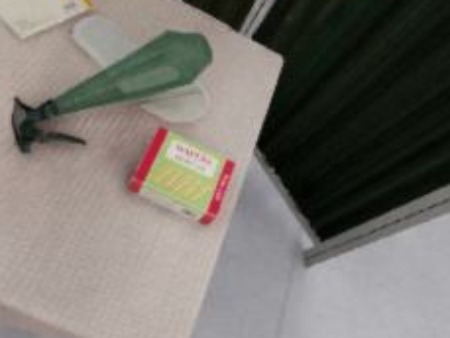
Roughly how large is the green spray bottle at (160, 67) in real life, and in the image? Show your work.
Physical span ~ 22.7 cm
Opposite edges: (89, 110), (208, 40)
Span in pixels = sqrt((208 - 89)**2 + (110 - 40)**2) = 138 px
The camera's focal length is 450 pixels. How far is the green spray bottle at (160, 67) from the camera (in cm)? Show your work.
Distance from the camera = focal length * physical span / span in pixels = 450 * 22.7 / 138 = 74.0 cm
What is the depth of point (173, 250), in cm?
67.2
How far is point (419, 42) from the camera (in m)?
0.917
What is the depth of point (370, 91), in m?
1.060
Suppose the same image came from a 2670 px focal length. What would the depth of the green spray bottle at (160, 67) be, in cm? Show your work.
Distance from the camera = focal length * physical span / span in pixels = 2670 * 22.7 / 138 = 439.2 cm
